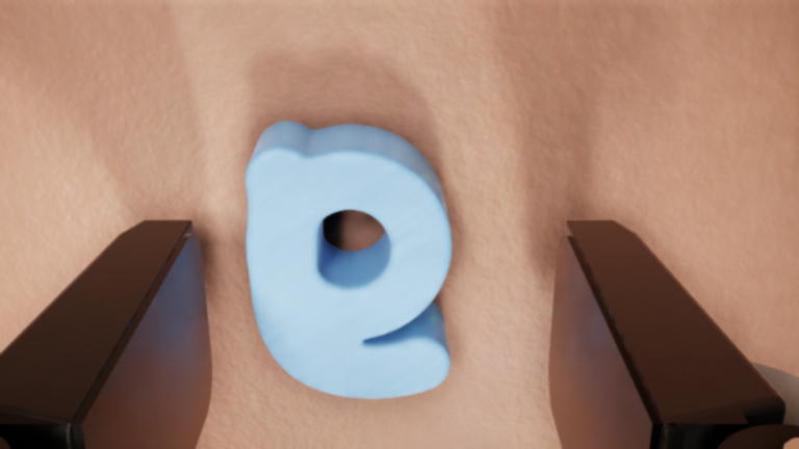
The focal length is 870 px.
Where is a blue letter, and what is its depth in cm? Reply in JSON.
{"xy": [366, 313], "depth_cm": 9.9}
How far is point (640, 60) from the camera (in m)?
0.099
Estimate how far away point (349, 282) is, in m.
0.099
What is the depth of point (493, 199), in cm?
10.6
